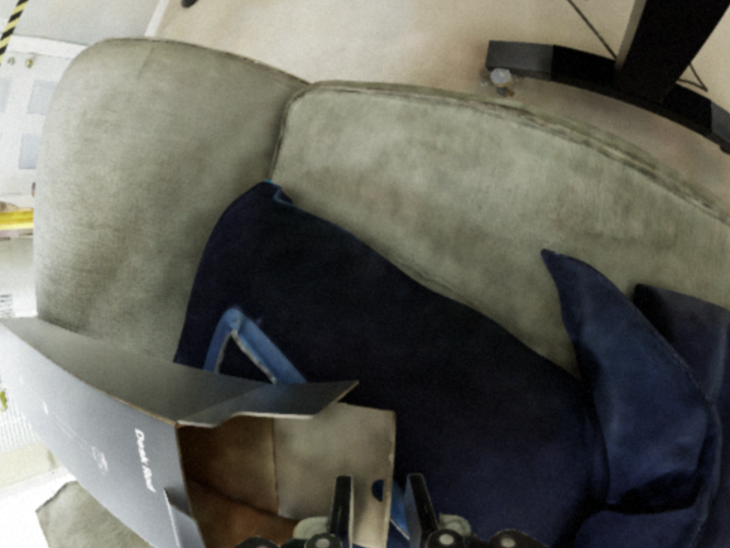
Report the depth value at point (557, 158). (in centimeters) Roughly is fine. 20 cm
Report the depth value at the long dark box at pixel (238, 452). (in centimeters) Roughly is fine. 15 cm
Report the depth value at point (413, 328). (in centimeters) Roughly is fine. 18 cm
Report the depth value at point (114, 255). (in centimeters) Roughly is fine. 25 cm
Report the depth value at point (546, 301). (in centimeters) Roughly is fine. 22 cm
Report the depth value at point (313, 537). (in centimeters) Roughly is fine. 7 cm
